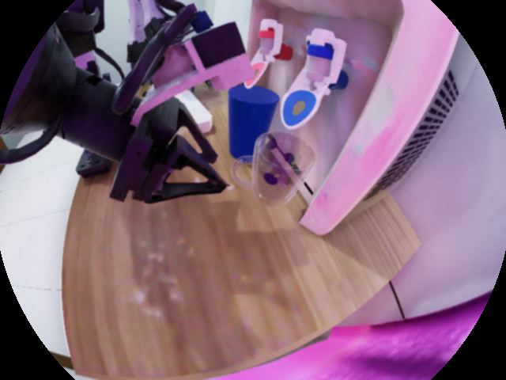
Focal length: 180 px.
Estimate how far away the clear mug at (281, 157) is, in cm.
23.8
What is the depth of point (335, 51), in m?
0.10
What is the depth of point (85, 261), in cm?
14.8
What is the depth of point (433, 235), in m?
0.21
